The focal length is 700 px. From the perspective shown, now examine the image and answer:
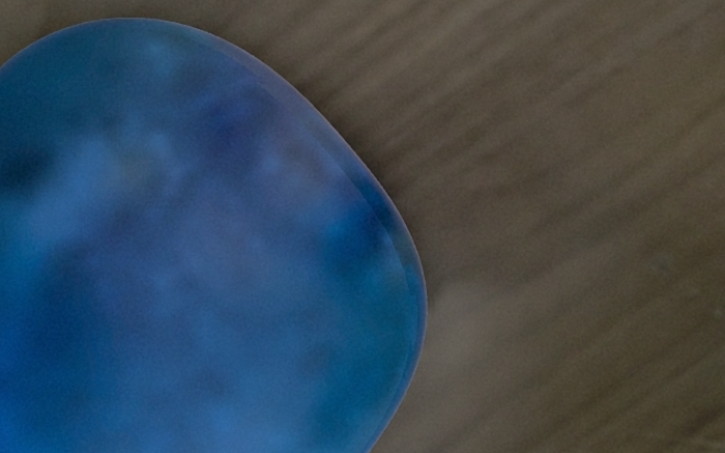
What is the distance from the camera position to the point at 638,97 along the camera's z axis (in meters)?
0.140

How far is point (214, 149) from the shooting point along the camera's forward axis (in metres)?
0.112

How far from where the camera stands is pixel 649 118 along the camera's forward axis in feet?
0.460

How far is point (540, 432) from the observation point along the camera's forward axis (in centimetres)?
14.8

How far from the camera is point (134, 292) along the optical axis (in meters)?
0.110

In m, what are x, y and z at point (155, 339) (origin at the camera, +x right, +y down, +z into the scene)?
(-0.032, 0.018, 0.110)

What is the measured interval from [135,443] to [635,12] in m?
0.120

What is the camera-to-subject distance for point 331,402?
4.44 inches

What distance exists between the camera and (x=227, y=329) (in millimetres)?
111

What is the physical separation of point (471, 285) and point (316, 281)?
0.144 ft

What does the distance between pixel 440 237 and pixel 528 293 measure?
2.1cm

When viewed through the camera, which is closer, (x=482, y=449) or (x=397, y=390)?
(x=397, y=390)

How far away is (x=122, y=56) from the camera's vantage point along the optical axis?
0.373 feet

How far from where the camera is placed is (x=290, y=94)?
11.8 cm

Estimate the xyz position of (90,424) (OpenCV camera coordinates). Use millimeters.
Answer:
(-43, 31, 110)

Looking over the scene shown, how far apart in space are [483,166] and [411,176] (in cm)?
1.4

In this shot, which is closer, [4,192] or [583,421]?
[4,192]

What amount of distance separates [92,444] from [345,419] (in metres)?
0.040

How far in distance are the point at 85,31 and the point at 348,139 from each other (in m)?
0.052

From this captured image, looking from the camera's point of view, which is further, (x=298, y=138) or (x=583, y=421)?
(x=583, y=421)

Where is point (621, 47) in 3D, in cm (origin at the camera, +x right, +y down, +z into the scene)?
(5.1, -3.5, 13.9)
